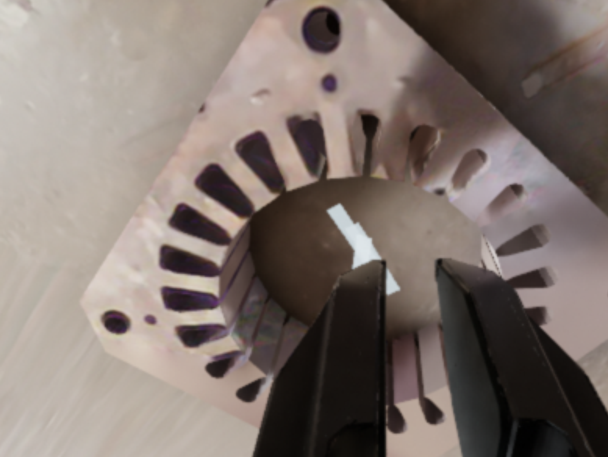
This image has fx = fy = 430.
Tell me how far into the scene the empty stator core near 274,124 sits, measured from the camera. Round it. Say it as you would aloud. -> Ten centimetres.
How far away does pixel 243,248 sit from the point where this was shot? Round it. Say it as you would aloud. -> Fifteen centimetres.
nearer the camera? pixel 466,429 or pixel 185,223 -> Pixel 466,429.
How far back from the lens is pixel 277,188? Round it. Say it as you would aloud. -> Eleven centimetres.
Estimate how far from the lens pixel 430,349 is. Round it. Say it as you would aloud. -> Fifteen centimetres.
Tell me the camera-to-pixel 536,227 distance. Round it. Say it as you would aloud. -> Eleven centimetres.
